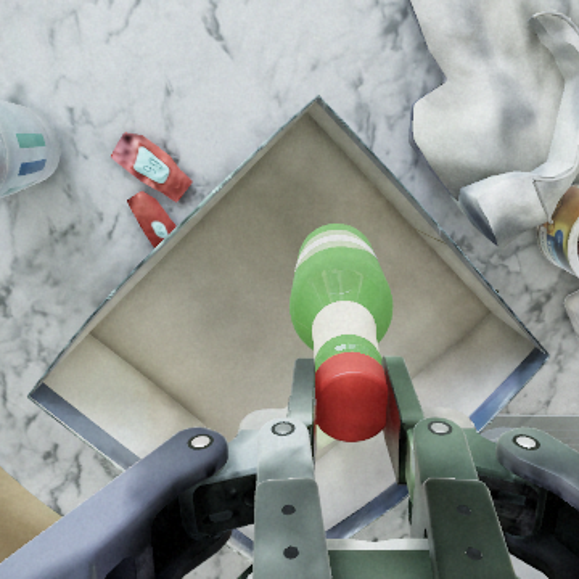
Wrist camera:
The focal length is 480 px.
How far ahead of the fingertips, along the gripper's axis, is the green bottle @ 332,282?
approx. 5.5 centimetres
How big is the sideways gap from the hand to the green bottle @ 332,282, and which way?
0.5 centimetres to the left
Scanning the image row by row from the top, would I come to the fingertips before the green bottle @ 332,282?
no
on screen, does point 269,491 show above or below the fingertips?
below
